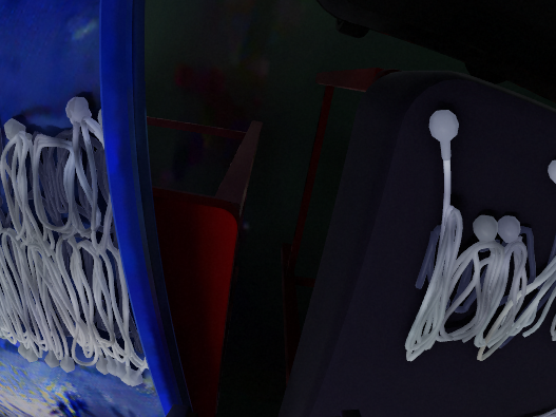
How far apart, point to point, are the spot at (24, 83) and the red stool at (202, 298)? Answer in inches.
8.4
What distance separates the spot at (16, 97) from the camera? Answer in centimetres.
21.4
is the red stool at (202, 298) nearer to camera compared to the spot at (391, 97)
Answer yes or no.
No
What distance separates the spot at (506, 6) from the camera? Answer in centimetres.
29.7
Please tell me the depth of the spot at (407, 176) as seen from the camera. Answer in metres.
0.182
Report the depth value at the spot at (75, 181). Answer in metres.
0.237
